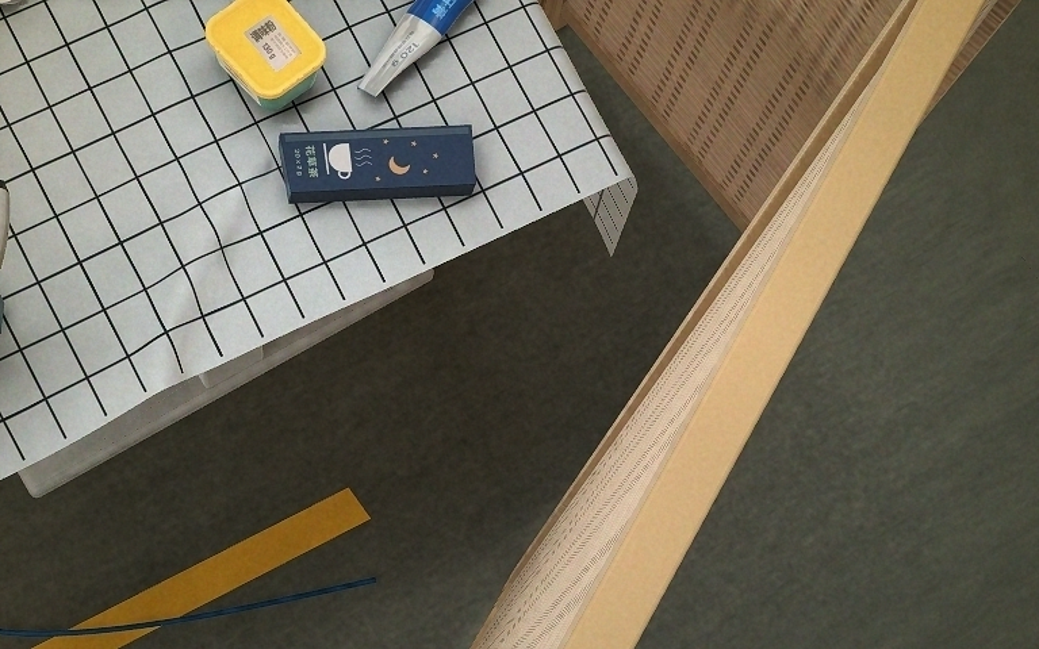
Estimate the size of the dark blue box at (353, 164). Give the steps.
True size ≈ 16.4 cm
Endpoints: (282, 168), (474, 159)
Size in the image = √((474 − 282)² + (168 − 159)²) = 192 px
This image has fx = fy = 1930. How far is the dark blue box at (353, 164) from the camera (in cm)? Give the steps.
Depth = focal length × true size ÷ size in the image = 1930 × 16.4 ÷ 192 = 164.9 cm
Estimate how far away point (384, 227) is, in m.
1.67
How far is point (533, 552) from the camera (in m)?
2.04
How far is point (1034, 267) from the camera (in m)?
2.53
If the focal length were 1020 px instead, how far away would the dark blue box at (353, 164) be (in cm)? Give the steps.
Depth = focal length × true size ÷ size in the image = 1020 × 16.4 ÷ 192 = 87.1 cm
